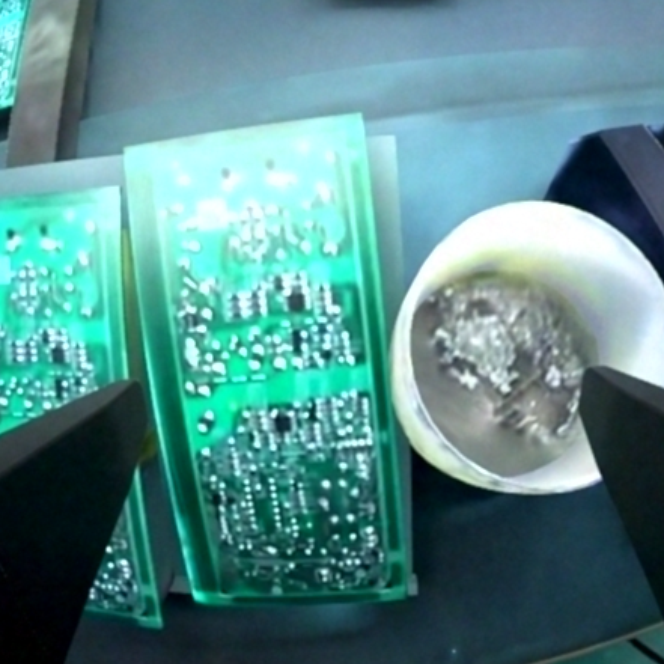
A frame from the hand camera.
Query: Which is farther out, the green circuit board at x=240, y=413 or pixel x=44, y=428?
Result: the green circuit board at x=240, y=413
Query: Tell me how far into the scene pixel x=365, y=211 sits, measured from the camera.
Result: 18.4 cm
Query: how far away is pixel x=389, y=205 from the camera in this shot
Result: 20.8 cm
